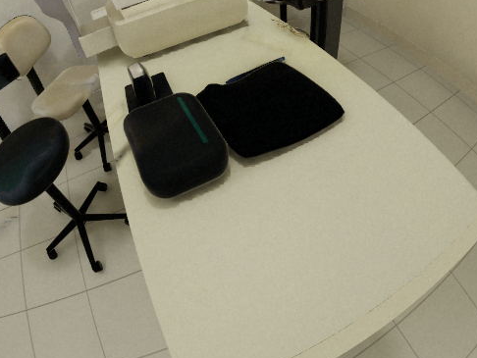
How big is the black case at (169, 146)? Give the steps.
Real span ≈ 12.5 cm
Edge pixels: (135, 160), (216, 128)
Span in the image = sqrt((216 - 135)^2 + (160 - 128)^2) = 87 px
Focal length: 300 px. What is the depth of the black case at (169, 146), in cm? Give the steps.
Distance from the camera = focal length * real span / span in the image = 300 * 12.5 / 87 = 43.1 cm
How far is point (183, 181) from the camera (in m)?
0.40
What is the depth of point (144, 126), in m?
0.46
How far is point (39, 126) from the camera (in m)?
0.99
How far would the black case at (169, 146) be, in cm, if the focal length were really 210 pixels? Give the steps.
Distance from the camera = focal length * real span / span in the image = 210 * 12.5 / 87 = 30.2 cm
